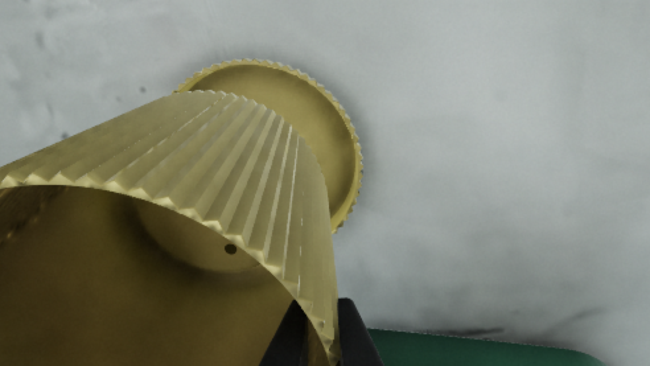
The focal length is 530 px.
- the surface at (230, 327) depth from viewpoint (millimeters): 183
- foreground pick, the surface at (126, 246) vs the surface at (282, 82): surface at (126, 246)
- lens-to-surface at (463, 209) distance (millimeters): 241
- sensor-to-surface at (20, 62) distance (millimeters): 233
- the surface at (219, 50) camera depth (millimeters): 223
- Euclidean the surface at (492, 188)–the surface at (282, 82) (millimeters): 104
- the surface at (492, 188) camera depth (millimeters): 236
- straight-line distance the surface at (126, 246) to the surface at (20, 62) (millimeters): 107
